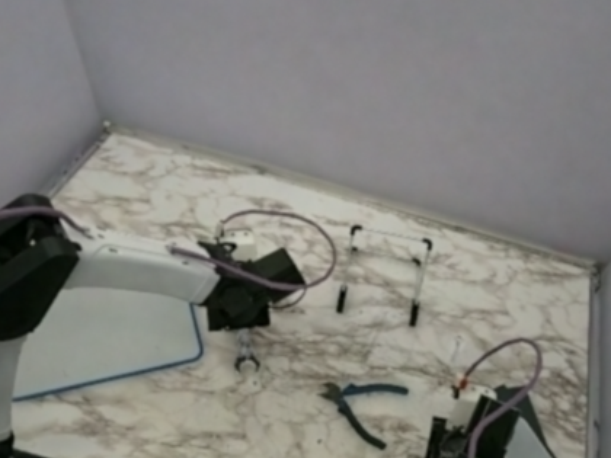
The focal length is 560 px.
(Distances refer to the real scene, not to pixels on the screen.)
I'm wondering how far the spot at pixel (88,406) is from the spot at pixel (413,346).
I'd say 55.1 cm.
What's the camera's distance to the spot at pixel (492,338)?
Approximately 102.0 cm.
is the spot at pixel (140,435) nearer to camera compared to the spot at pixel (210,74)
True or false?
true
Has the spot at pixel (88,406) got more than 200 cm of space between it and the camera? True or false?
false
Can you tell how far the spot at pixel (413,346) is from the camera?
I'd estimate 100.3 cm.
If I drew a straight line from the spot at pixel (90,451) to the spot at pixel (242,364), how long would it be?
Just about 25.9 cm.
